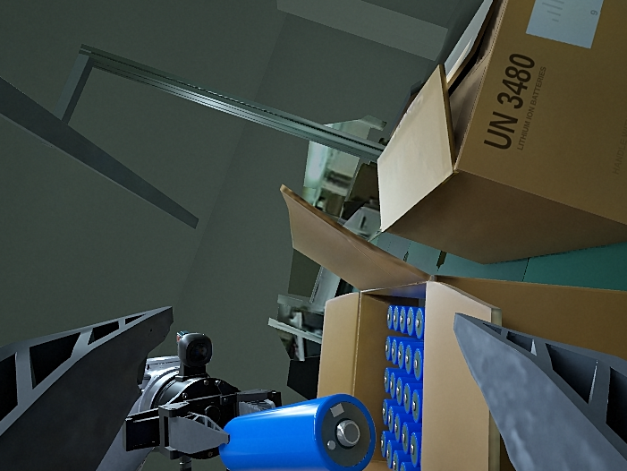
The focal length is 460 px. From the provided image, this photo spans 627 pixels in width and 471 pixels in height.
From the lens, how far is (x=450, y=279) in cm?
37.0

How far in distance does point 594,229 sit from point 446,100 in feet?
0.75

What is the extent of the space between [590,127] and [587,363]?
514 millimetres

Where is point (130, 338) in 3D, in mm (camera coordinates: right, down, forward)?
(-38, 21, 95)

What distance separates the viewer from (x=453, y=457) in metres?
0.27

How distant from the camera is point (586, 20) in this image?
0.53 metres

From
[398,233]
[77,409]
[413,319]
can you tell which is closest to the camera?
[77,409]

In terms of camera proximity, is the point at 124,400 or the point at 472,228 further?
the point at 472,228

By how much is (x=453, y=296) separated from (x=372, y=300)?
54.9 centimetres

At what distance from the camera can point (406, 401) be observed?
2.058 ft

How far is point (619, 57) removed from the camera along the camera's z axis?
519mm

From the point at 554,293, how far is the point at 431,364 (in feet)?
0.41

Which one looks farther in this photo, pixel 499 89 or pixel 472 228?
pixel 472 228

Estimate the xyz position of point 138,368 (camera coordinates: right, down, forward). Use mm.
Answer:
(-38, 29, 99)

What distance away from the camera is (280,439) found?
0.860 ft

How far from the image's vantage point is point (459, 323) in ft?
0.38

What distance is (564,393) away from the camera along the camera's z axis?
7.1 centimetres

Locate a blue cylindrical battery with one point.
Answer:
(305,428)
